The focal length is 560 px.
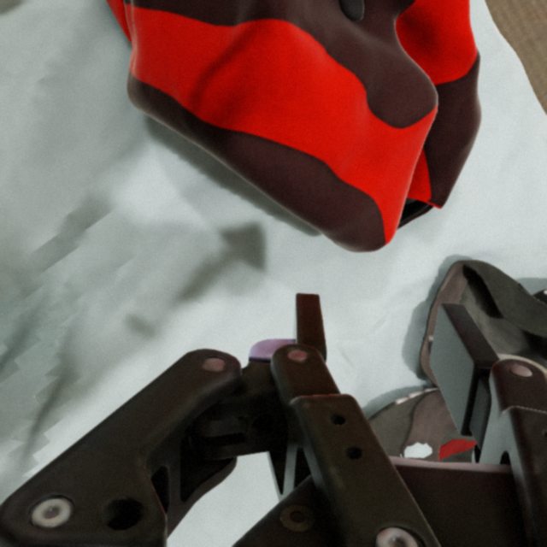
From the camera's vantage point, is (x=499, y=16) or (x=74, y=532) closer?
(x=74, y=532)

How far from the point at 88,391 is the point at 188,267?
0.077 metres

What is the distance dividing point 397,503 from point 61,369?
0.228 m

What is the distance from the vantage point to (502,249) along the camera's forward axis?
366 millimetres

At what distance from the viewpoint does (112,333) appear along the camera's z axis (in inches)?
10.63

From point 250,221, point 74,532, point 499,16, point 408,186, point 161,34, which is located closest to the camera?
point 74,532

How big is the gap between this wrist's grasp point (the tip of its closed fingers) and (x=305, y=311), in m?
0.029

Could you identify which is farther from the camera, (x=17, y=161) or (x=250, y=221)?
(x=250, y=221)

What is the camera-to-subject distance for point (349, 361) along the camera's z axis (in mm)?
336

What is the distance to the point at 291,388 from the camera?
0.112 m

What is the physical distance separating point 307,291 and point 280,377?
8.00 inches

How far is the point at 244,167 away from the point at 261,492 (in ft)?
0.605

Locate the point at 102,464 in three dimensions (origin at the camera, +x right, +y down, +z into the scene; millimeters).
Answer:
(-27, 30, 89)

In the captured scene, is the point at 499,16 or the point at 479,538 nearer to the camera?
the point at 479,538

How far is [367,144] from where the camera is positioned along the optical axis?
22.5 centimetres

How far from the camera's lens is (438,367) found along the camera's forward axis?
0.536 feet

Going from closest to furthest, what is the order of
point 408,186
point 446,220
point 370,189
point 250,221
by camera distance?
point 370,189 < point 408,186 < point 250,221 < point 446,220

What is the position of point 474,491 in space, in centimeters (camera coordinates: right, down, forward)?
(3.3, 3.6, 9.2)

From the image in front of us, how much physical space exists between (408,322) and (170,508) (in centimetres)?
27.1

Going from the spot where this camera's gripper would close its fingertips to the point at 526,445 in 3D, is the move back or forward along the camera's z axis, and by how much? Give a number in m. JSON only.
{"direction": "back", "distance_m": 0.079}

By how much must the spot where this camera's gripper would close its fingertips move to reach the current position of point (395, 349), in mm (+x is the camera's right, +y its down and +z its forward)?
(46, 31, 181)

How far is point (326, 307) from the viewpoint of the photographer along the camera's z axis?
0.323 metres

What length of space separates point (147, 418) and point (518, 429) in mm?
66

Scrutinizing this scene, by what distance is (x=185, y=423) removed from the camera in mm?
105

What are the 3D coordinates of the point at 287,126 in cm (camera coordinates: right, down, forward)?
(0.5, -5.3, 19.9)

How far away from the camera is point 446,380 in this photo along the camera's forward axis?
6.11 inches

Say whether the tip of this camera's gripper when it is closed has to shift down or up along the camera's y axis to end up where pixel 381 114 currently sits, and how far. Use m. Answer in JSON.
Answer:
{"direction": "up", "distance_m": 0.081}
